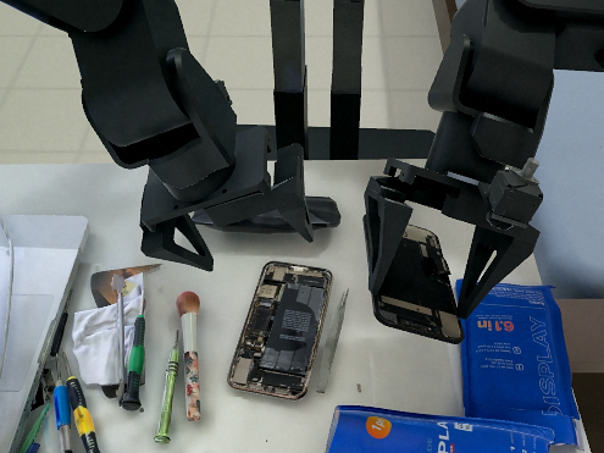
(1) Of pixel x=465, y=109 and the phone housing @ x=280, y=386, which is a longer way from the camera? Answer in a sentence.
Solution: The phone housing @ x=280, y=386, it's more distant.
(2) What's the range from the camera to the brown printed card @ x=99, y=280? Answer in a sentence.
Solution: The camera is 0.718 m from the brown printed card @ x=99, y=280.
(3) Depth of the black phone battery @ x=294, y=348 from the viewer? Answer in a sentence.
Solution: That's 0.652 m.
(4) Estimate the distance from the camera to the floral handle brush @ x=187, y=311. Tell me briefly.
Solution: Somewhere near 0.668 m.
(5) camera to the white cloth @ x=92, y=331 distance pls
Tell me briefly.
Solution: Around 0.673 m.
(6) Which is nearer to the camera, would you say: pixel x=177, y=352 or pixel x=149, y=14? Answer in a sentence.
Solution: The nearer one is pixel x=149, y=14.
